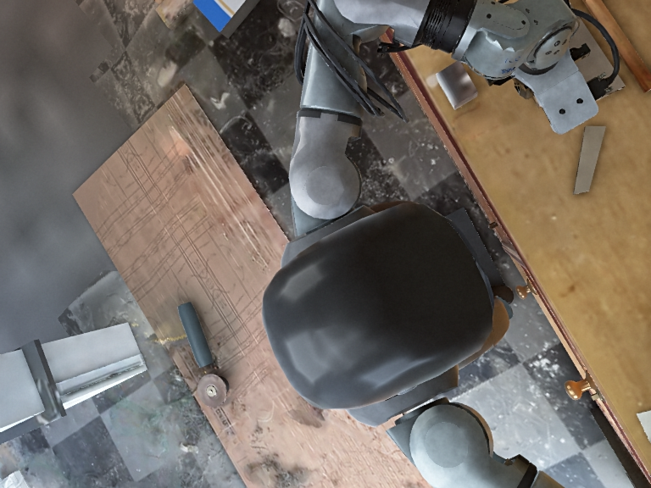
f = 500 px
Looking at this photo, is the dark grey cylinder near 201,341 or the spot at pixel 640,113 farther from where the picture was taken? The dark grey cylinder near 201,341
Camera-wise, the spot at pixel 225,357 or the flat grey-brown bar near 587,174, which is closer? The flat grey-brown bar near 587,174
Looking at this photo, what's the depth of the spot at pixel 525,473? 0.42 m
